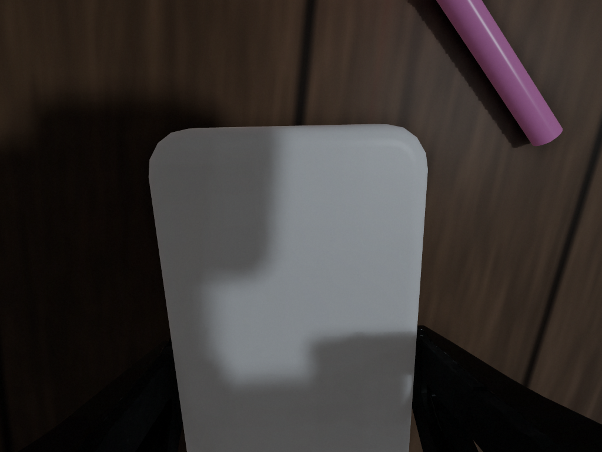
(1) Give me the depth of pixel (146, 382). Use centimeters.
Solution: Approx. 7.0 centimeters
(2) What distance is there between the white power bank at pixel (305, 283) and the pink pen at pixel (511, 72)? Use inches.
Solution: Approx. 3.0 inches
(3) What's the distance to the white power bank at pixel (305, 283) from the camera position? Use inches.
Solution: Approx. 3.1 inches
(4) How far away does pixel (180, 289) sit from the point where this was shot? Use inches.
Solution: Approx. 3.0 inches
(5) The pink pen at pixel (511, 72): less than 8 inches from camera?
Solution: Yes
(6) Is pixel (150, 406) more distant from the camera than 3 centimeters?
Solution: Yes
